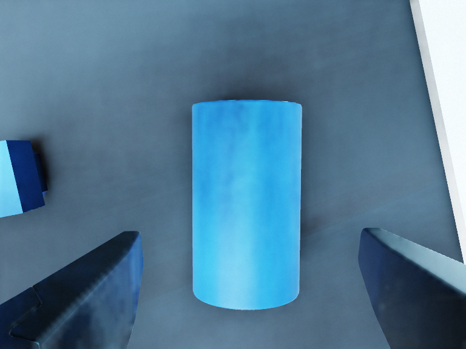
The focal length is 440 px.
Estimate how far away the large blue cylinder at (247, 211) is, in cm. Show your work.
Real size: about 5.7 cm
Opposite edges: (247, 100), (247, 309)
Size in the image = 309 - 100 = 209 px
Depth = focal length * real size / size in the image = 440 * 5.7 / 209 = 12.0 cm
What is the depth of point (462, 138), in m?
0.146
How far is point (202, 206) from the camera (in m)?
0.124
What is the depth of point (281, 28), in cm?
14.8
